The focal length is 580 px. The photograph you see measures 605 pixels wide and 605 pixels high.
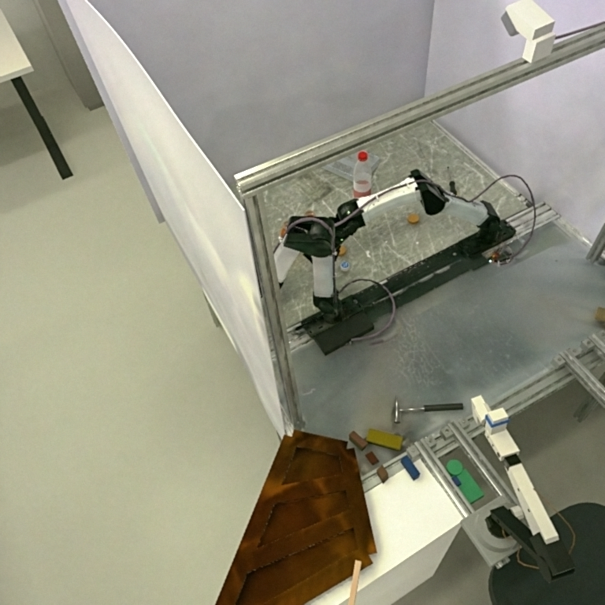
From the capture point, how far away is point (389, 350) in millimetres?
1773

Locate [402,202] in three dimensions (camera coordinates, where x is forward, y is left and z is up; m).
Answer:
(1.691, -0.292, 0.292)

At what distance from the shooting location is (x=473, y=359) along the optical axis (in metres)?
1.739

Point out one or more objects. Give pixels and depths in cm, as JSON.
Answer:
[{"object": "hammer", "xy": [432, 407], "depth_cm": 164.1}, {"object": "brown wooden tray", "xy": [295, 535], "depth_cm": 145.6}, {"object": "translucent bottle", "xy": [361, 175], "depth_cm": 199.5}, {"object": "yellow block", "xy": [393, 443], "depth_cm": 158.4}]

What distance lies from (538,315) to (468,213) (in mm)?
387

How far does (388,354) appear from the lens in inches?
69.46

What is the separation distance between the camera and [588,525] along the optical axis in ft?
5.548

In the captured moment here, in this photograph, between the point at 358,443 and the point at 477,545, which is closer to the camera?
the point at 477,545

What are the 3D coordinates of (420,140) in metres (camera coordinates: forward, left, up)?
(2.319, -0.473, 0.650)

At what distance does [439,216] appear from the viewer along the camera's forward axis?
2076mm

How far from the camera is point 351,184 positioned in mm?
2202

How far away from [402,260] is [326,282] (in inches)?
16.79

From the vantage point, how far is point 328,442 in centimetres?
159.1

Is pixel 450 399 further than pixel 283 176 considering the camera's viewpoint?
Yes

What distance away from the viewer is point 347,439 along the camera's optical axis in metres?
1.624

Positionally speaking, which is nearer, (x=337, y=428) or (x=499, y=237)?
(x=337, y=428)

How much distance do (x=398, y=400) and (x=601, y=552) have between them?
0.720 metres

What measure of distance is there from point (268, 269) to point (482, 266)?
1.072m
